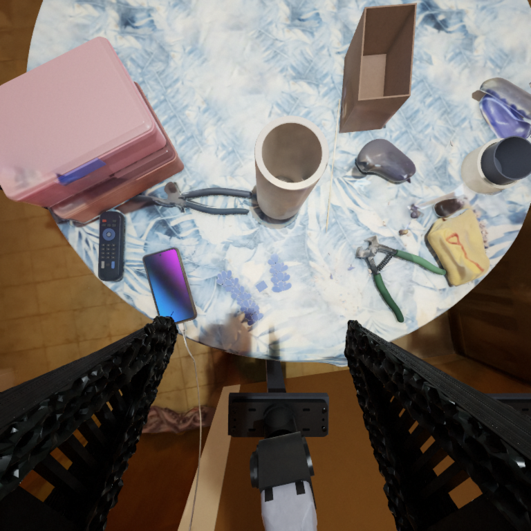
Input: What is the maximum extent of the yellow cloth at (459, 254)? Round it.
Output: 14 cm
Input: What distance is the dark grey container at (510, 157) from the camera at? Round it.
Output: 40 cm
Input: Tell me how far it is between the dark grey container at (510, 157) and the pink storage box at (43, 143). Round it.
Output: 89 cm
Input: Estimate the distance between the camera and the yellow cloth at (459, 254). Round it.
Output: 37 cm
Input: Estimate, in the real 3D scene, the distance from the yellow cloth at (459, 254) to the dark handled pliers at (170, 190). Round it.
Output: 61 cm
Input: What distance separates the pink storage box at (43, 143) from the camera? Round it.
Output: 29 cm
